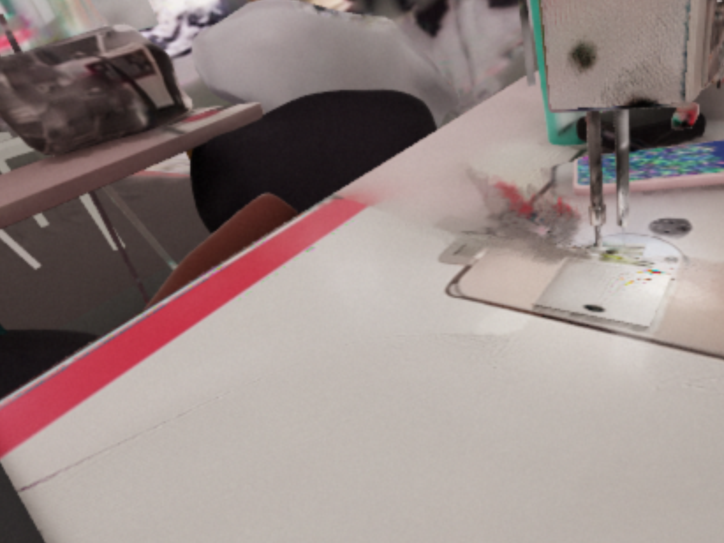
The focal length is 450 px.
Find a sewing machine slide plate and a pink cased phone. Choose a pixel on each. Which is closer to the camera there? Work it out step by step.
Sewing machine slide plate: pixel (622, 291), depth ≈ 25.4 cm
Pink cased phone: pixel (709, 157), depth ≈ 35.2 cm
Depths: 25.4 < 35.2
Answer: sewing machine slide plate
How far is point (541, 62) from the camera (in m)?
0.461
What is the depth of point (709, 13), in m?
0.185
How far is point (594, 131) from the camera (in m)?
0.253
